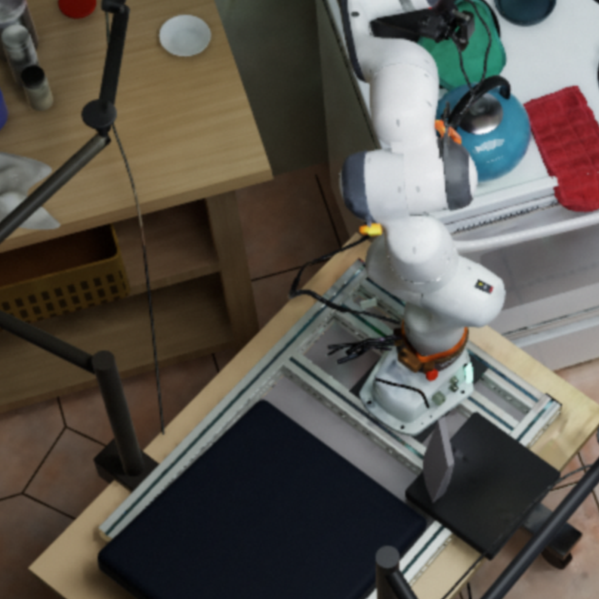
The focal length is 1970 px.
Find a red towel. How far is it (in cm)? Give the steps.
Pixel: (579, 136)
Opposite edges: (554, 93), (596, 209)
Size in the image = sqrt((596 - 554)**2 + (209 - 93)**2) = 123 px
True size ~ 24.8 cm
Distance from the camera = focal length * true size / size in the image = 1970 * 24.8 / 123 = 397.2 cm
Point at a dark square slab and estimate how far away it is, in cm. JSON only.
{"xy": [252, 508], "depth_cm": 351.7}
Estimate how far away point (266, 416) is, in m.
3.627
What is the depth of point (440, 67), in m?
3.811
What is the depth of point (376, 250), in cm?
339.7
